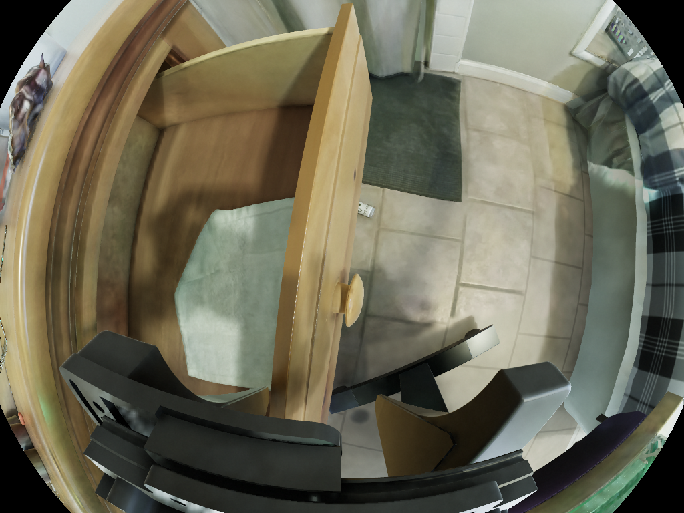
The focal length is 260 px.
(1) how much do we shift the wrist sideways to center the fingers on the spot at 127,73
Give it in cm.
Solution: Left: 19.7 centimetres
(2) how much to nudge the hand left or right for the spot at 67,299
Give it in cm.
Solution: Left: 23.1 centimetres
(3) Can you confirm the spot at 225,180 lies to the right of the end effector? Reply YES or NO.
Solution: NO
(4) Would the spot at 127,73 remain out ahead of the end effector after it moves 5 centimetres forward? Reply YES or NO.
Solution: YES
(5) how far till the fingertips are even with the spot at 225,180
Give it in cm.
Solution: 23.5 centimetres
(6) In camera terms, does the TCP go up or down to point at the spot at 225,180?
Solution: Up
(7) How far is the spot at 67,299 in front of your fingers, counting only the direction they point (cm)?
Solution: 1.2 centimetres
